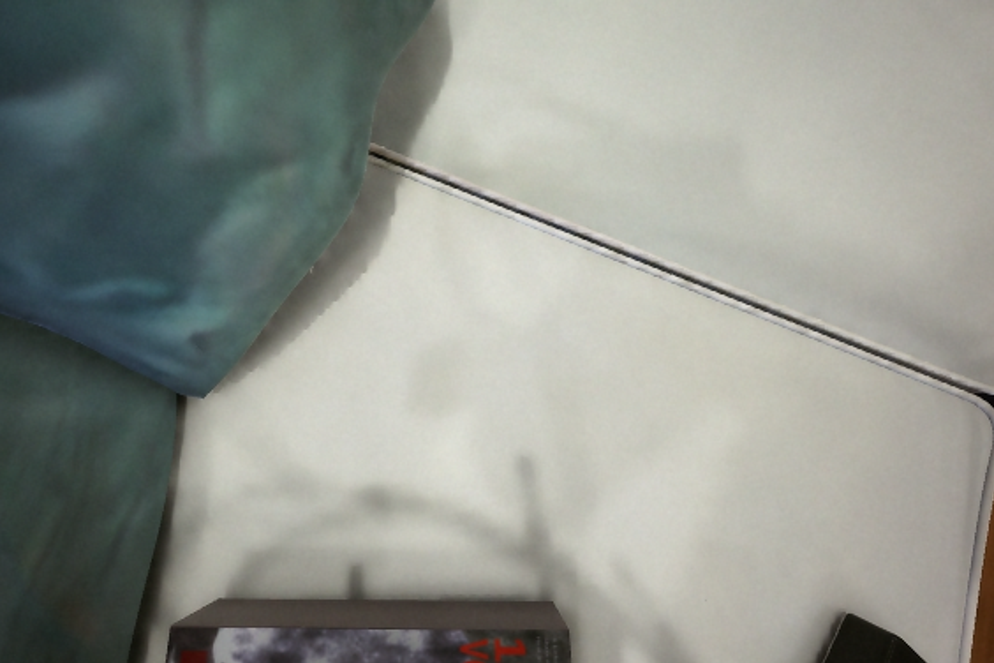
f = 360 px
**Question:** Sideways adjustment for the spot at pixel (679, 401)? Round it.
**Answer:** 0.14 metres to the right

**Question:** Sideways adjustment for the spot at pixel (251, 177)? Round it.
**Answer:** 0.07 metres to the left

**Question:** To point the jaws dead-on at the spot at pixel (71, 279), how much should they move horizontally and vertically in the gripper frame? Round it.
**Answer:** 0.14 metres to the left; 0.09 metres up

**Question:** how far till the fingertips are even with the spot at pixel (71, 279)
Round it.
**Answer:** ~0.07 metres

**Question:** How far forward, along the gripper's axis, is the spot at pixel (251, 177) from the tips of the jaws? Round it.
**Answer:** ~0.09 metres

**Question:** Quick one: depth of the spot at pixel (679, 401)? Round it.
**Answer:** ~0.21 metres

